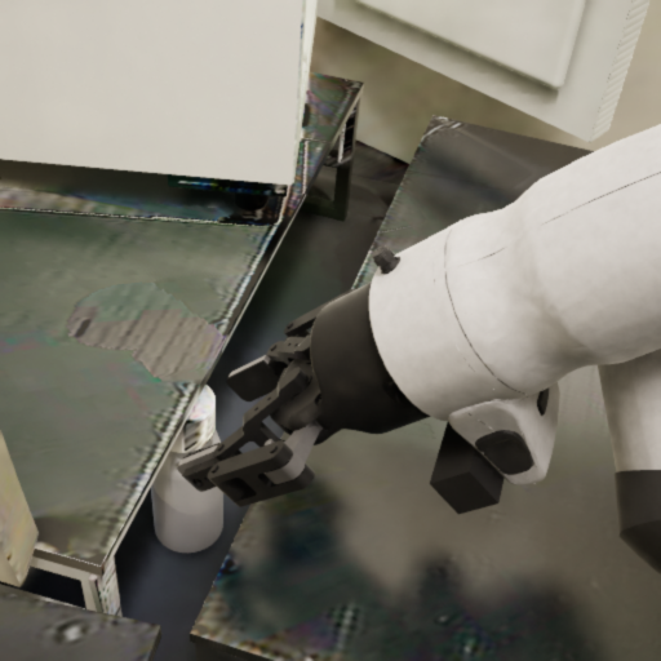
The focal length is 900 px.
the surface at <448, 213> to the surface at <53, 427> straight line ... 399 millimeters.
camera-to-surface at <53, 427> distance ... 561 millimeters.
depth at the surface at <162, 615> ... 656 millimeters.
